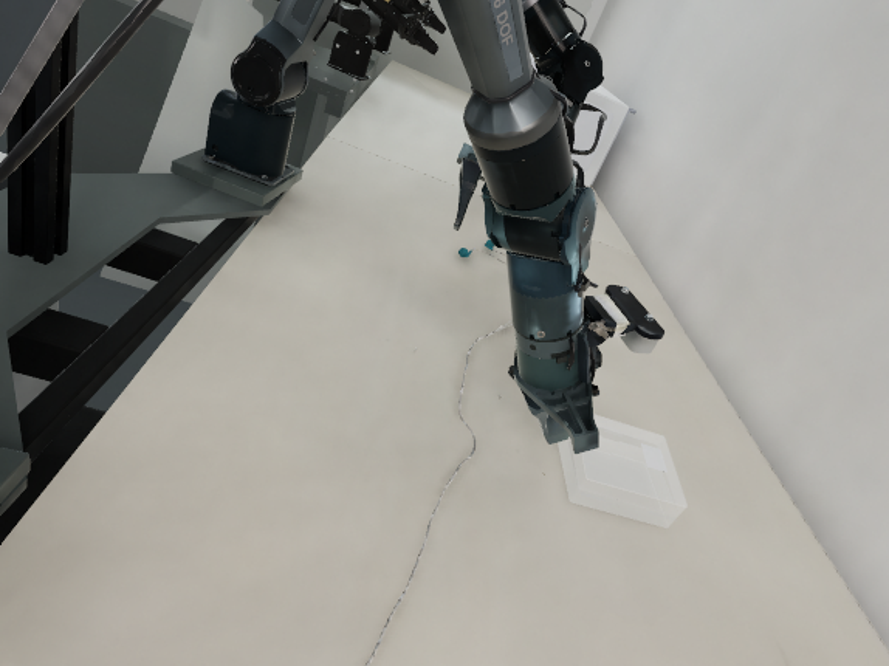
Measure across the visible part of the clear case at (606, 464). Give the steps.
Physical size ~ 12.0 cm
Opposite edges: (559, 451), (681, 485)
Size in the image = sqrt((681 - 559)**2 + (485 - 451)**2) = 127 px
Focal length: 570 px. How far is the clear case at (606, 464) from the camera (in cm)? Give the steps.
Depth = focal length * physical size / size in the image = 570 * 12.0 / 127 = 53.9 cm
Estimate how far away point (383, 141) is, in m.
1.246
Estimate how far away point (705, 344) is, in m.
0.950
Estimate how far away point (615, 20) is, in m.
2.058
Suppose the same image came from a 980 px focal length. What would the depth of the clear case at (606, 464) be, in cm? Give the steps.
Depth = focal length * physical size / size in the image = 980 * 12.0 / 127 = 92.6 cm
